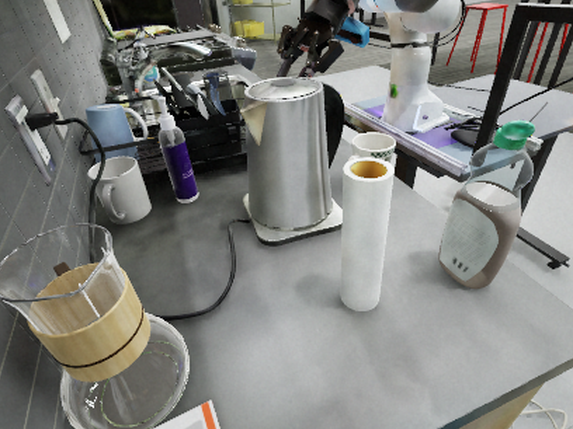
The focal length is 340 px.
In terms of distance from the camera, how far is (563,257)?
1590mm

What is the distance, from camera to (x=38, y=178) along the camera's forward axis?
449 mm

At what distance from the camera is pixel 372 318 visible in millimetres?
455

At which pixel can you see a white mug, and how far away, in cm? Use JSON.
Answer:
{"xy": [118, 203], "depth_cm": 61.9}

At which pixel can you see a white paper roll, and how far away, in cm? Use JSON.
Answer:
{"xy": [365, 253], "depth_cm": 40.1}

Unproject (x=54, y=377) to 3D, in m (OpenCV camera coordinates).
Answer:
(-0.242, 0.169, 0.345)

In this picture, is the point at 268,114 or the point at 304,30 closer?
the point at 268,114

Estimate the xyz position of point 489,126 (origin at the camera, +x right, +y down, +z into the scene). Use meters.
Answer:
(0.450, -0.197, 0.769)

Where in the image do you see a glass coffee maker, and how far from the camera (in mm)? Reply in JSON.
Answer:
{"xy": [118, 394], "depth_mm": 314}

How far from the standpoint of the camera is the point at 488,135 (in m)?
0.780

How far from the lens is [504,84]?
71.1 cm

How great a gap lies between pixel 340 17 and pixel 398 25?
0.433 meters

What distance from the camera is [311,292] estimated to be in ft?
1.626

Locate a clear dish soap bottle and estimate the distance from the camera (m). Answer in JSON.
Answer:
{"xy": [475, 262], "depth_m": 0.458}

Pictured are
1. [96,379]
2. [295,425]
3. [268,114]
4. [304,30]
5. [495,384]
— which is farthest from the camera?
[304,30]

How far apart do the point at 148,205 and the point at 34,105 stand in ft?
0.809

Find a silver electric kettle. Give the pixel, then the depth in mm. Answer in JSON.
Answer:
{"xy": [277, 112], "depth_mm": 473}

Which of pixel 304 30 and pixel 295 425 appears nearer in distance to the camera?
pixel 295 425

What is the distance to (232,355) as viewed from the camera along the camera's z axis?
423 mm

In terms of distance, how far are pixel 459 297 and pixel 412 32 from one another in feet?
2.723

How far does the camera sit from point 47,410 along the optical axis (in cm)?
31.6

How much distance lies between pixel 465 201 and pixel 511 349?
183mm

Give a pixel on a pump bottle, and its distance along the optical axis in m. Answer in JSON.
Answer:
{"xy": [176, 147], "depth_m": 0.623}
